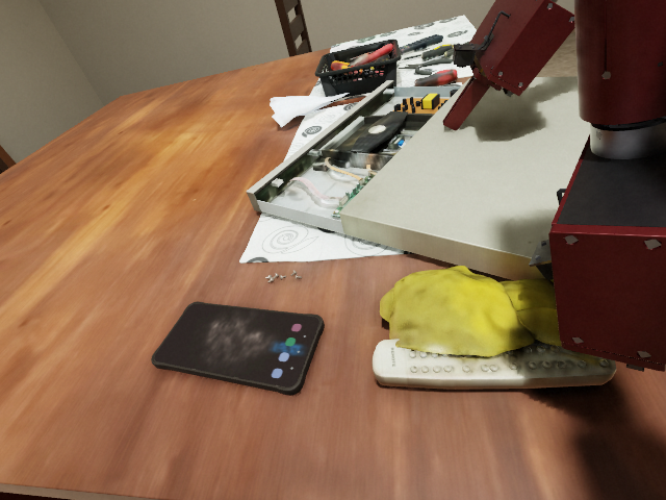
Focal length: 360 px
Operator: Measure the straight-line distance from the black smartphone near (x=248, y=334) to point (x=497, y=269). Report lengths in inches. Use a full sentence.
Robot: The estimated distance from point (x=497, y=269) to the black smartphone near (x=248, y=334) is 10.0 inches.
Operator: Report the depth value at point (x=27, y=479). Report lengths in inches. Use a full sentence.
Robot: Point (x=27, y=479) has a depth from the camera of 12.2 inches.
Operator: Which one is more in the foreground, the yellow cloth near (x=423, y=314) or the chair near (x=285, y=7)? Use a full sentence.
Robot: Of the two, the yellow cloth near (x=423, y=314) and the chair near (x=285, y=7), the one nearest the camera is the yellow cloth.
